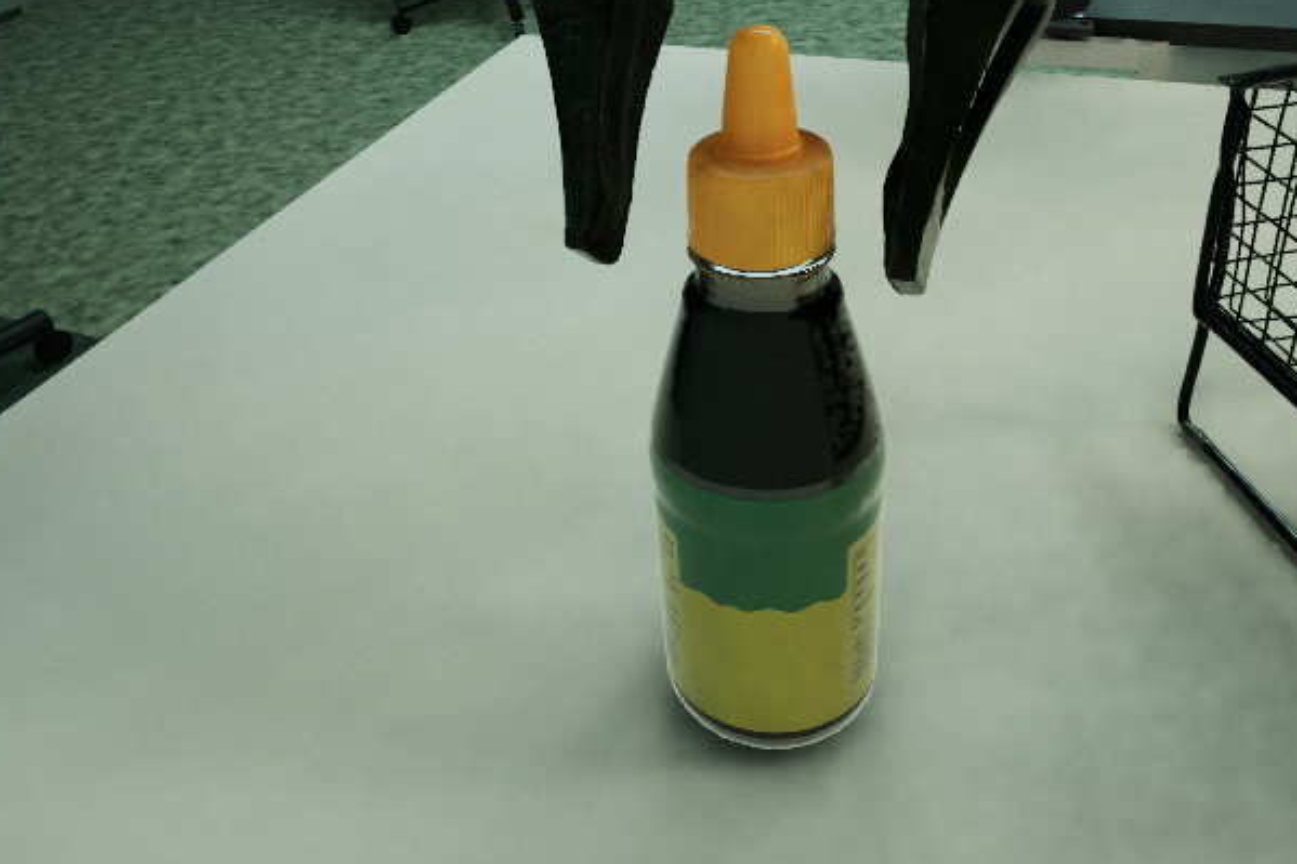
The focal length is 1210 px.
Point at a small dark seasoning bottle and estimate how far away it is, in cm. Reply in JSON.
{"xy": [739, 655], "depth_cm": 28.6}
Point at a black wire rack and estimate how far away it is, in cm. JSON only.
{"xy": [1202, 302], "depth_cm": 38.2}
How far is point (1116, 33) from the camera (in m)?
0.672
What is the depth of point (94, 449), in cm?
44.4
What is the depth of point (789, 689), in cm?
29.0
